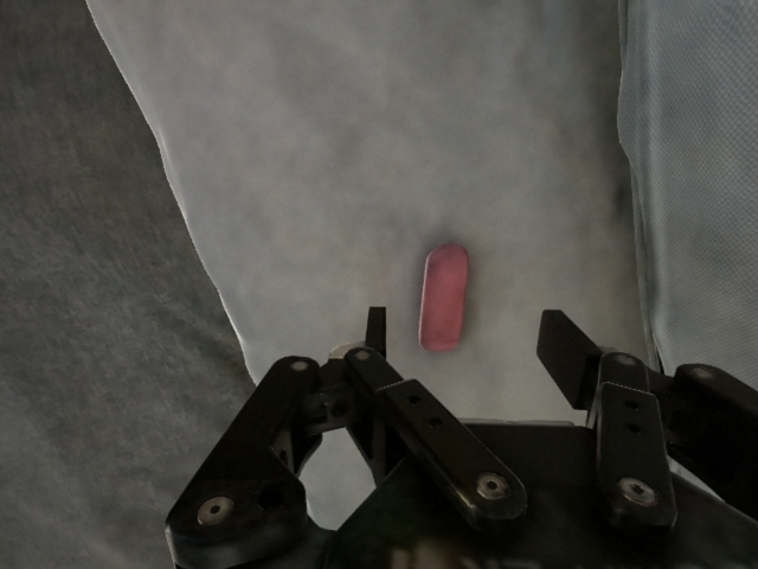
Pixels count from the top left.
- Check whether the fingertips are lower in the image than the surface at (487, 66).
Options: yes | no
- yes
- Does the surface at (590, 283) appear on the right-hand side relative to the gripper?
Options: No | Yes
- Yes
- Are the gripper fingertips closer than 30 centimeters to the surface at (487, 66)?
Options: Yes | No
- Yes
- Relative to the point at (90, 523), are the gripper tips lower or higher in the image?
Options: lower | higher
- higher
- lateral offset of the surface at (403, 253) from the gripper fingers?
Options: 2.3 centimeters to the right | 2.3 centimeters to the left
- 2.3 centimeters to the left
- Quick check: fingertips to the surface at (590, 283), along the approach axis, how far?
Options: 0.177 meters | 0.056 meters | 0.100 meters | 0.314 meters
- 0.056 meters
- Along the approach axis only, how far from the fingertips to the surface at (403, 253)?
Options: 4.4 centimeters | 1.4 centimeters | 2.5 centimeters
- 4.4 centimeters
